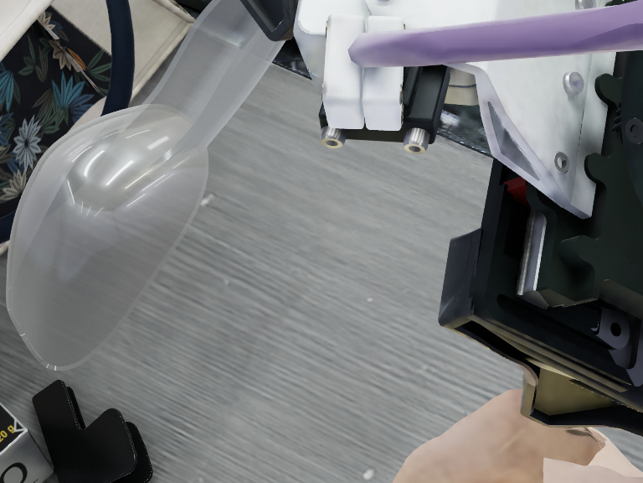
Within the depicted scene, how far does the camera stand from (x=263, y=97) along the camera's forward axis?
94.3cm

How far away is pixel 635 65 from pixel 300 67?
2.181ft

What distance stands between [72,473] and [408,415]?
6.58 inches

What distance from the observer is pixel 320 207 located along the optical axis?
898 mm

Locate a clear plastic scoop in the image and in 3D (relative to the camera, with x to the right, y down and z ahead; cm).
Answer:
(96, 244), at (-7.8, 0.1, 58.4)

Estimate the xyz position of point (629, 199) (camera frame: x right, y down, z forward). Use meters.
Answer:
(0.068, -0.009, 0.371)

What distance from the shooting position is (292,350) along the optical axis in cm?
85.3

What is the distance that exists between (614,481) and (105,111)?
0.34 m

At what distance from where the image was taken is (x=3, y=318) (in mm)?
884

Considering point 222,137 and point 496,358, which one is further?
point 222,137

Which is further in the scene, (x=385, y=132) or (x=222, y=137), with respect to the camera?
(x=222, y=137)

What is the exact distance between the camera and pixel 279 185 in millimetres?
909

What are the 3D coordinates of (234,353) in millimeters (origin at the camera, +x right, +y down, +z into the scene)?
(-44, 57, 856)

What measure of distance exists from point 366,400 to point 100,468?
0.14m

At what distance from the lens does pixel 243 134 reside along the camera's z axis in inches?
36.64

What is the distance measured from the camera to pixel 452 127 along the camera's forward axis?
912 millimetres

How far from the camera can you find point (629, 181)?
1.222 ft

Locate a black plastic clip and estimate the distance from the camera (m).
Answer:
(113, 455), 0.812 m

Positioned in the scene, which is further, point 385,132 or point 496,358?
point 496,358
